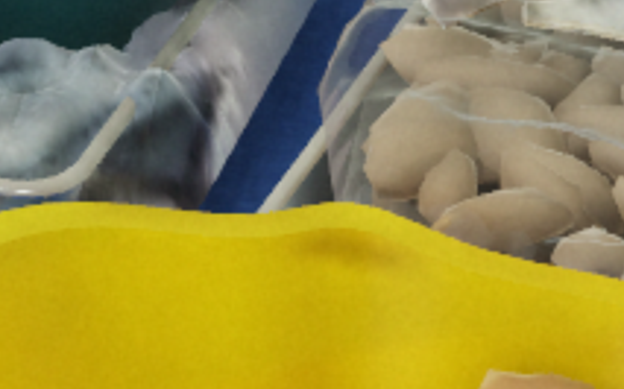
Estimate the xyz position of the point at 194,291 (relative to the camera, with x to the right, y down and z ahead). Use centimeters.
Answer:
(-2.7, 2.2, 58.7)

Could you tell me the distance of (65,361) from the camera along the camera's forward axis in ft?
1.937

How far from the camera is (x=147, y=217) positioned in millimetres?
589

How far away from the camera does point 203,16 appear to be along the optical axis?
72.2cm

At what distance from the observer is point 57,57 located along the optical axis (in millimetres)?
699

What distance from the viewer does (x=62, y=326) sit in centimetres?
58.9

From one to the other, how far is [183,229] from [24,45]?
0.136 m

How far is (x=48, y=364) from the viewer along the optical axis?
1.930ft

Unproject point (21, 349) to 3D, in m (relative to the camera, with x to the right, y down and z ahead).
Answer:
(-0.067, 0.036, 0.585)

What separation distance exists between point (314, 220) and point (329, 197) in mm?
78

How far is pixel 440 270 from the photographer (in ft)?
1.890

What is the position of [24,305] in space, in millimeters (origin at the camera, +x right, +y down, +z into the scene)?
(-66, 26, 584)

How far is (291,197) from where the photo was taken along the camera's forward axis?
25.31 inches

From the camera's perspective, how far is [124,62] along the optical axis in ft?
2.302
